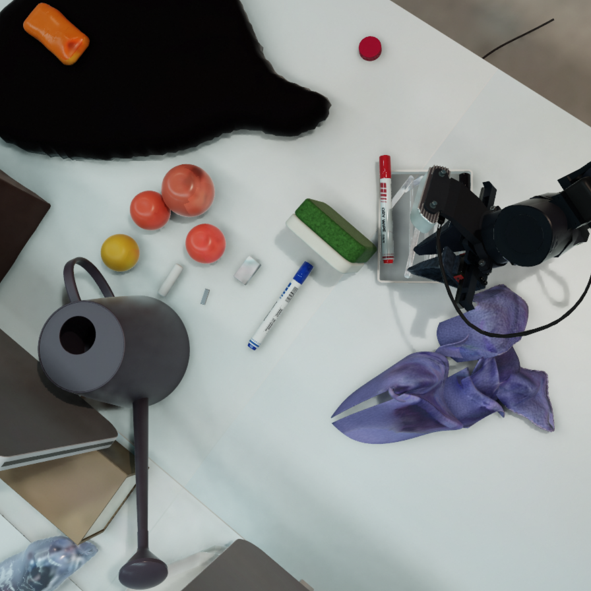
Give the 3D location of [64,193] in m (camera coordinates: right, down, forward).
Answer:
(-0.332, -0.147, 1.043)

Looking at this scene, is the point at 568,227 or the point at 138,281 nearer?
the point at 568,227

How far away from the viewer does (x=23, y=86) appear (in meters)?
1.006

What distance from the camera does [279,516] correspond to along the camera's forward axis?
37.21 inches

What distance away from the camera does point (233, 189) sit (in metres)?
1.004

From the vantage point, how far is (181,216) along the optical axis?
1.012m

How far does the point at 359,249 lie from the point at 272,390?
0.752 feet

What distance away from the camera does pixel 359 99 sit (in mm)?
989

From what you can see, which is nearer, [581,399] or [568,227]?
[568,227]

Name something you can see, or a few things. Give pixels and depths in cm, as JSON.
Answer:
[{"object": "green sponge", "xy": [342, 234], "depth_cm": 87.6}, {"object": "red marker", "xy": [384, 217], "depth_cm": 94.3}, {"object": "dark watering can", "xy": [78, 345], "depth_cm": 98.0}, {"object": "purple cloth", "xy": [462, 407], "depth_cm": 90.1}, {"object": "toy tomato", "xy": [190, 195], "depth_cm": 93.8}, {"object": "orange packet", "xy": [62, 30], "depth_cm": 97.4}]

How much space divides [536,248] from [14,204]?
0.667 metres

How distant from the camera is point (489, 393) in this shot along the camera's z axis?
899 mm

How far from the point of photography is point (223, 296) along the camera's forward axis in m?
0.989

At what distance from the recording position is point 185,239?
0.969 metres

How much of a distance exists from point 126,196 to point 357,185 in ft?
1.072

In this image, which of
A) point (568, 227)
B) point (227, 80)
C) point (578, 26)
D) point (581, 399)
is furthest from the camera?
point (578, 26)

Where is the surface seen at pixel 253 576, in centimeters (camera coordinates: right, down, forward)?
(-4.7, 31.8, 82.6)

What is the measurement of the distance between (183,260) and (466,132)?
16.64 inches
